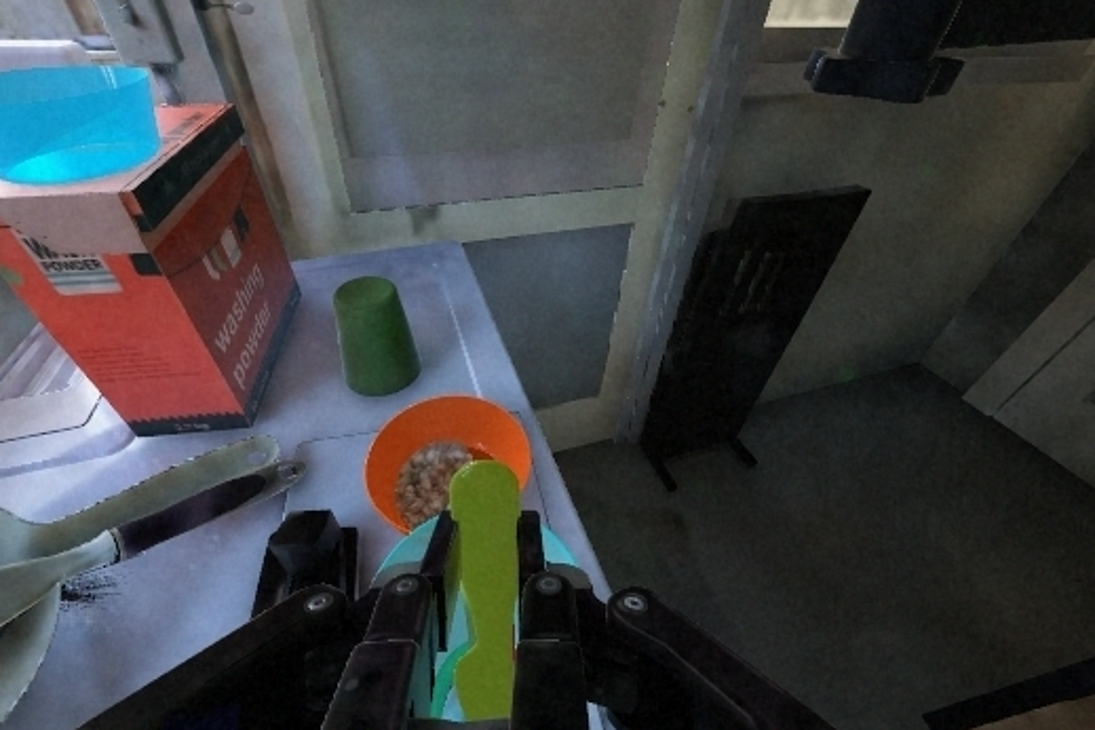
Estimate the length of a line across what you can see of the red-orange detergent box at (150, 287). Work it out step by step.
Real size: about 22.1 cm
Edges: (46, 330), (279, 236)
Size in pixels = sqrt((279 - 46)^2 + (330 - 236)^2) = 251 px
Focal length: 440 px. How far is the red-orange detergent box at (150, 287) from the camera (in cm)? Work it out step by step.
Depth = focal length * real size / size in pixels = 440 * 22.1 / 251 = 38.7 cm
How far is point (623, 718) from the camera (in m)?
0.095
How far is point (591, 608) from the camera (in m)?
0.104
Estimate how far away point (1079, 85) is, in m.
1.137
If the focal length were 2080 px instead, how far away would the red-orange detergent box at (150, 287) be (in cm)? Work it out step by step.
Depth = focal length * real size / size in pixels = 2080 * 22.1 / 251 = 183.1 cm
